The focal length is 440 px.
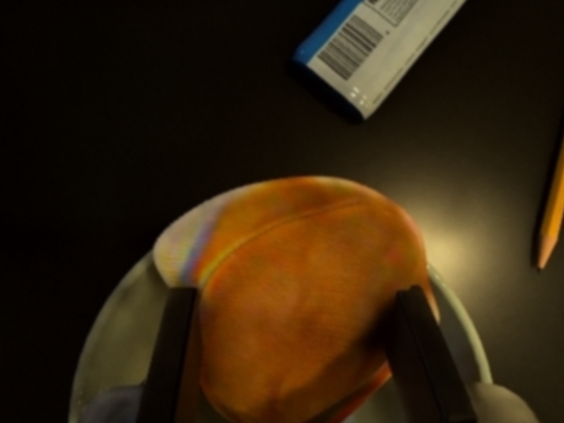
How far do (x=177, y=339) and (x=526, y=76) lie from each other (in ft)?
0.65

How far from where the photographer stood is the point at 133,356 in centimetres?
13.7

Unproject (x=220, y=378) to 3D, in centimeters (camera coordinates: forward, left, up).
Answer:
(12.4, 1.8, -4.7)

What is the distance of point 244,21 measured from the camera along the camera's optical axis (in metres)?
0.20

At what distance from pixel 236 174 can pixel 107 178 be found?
0.06m

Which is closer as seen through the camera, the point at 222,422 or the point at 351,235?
the point at 351,235

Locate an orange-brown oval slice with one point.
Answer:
[282, 305]

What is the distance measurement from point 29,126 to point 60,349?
3.80 inches

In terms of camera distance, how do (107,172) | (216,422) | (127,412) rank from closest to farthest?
(127,412) → (216,422) → (107,172)

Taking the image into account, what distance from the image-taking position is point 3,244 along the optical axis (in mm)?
180

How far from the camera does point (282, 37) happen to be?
0.655 feet

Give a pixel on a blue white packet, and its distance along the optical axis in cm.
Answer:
(372, 54), 18.5 cm

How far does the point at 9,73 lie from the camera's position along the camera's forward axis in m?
0.19

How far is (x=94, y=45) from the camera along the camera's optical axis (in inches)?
7.60

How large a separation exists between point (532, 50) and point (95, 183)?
21.0cm

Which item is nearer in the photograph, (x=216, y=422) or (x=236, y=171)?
(x=216, y=422)

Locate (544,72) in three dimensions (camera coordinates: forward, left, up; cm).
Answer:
(20.7, -12.2, 6.5)

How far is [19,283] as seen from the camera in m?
0.18

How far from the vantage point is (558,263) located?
0.20m
